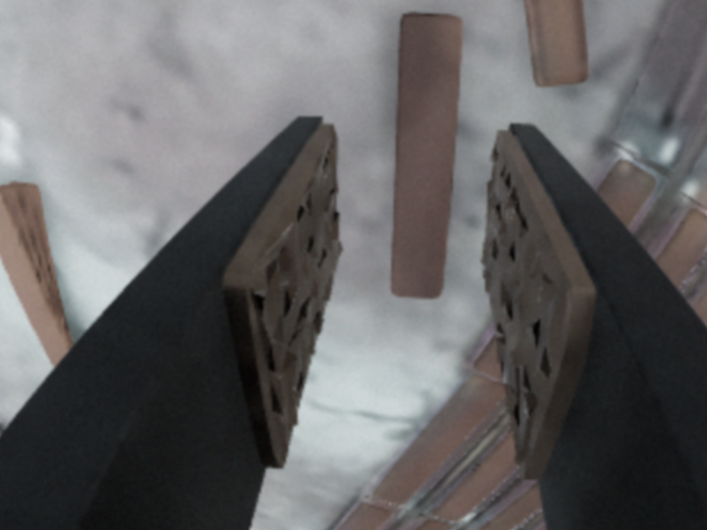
camera-to-point at x=435, y=476 distance (meters): 0.156
camera-to-brown strip at x=415, y=202 distance (meters): 0.109
camera-to-point at x=456, y=124 distance (meters): 0.101
